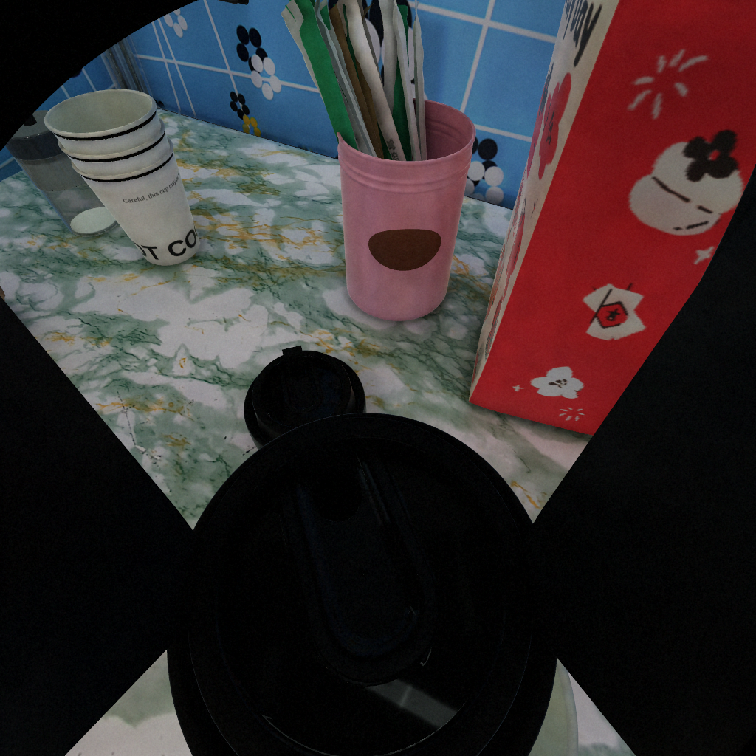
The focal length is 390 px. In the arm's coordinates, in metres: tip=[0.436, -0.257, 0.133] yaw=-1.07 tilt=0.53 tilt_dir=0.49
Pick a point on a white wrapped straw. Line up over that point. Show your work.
White wrapped straw: pixel (356, 35)
Spot straight below the gripper: (368, 613)
Gap right in the picture ≈ -0.011 m
Gap up in the picture ≈ 0.348 m
Picture right, in the arm's axes = (cos(yaw), sin(yaw)) = (cos(-1.07), sin(-1.07)) = (0.480, -0.877)
Picture up, in the arm's axes = (-sin(yaw), cos(yaw)) = (0.877, 0.480)
Move = gap right × picture right + gap up × picture up = -0.011 × (0.480, -0.877) + 0.348 × (0.877, 0.480) = (0.300, 0.177) m
Target = tip + move = (0.436, -0.257) + (0.300, 0.177) = (0.736, -0.080) m
Distance to move = √(0.300² + 0.177²) = 0.348 m
Lined up to begin with (within 0.02 m)? 0.348 ≥ 0.02, so no
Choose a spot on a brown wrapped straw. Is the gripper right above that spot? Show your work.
Brown wrapped straw: pixel (368, 124)
Spot straight below the gripper: (368, 613)
Gap right in the picture ≈ -0.003 m
Gap up in the picture ≈ 0.325 m
Picture right, in the arm's axes = (cos(yaw), sin(yaw)) = (cos(-1.07), sin(-1.07)) = (0.480, -0.877)
Picture up, in the arm's axes = (-sin(yaw), cos(yaw)) = (0.877, 0.480)
Move = gap right × picture right + gap up × picture up = -0.003 × (0.480, -0.877) + 0.325 × (0.877, 0.480) = (0.284, 0.159) m
Target = tip + move = (0.436, -0.257) + (0.284, 0.159) = (0.720, -0.098) m
Distance to move = √(0.284² + 0.159²) = 0.325 m
Lined up (within 0.02 m)? 0.325 ≥ 0.02, so no
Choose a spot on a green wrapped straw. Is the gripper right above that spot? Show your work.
Green wrapped straw: pixel (328, 86)
Spot straight below the gripper: (368, 613)
Gap right in the picture ≈ -0.030 m
Gap up in the picture ≈ 0.304 m
Picture right, in the arm's axes = (cos(yaw), sin(yaw)) = (cos(-1.07), sin(-1.07)) = (0.480, -0.877)
Picture up, in the arm's axes = (-sin(yaw), cos(yaw)) = (0.877, 0.480)
Move = gap right × picture right + gap up × picture up = -0.030 × (0.480, -0.877) + 0.304 × (0.877, 0.480) = (0.252, 0.172) m
Target = tip + move = (0.436, -0.257) + (0.252, 0.172) = (0.688, -0.085) m
Distance to move = √(0.252² + 0.172²) = 0.305 m
Lined up (within 0.02 m)? 0.305 ≥ 0.02, so no
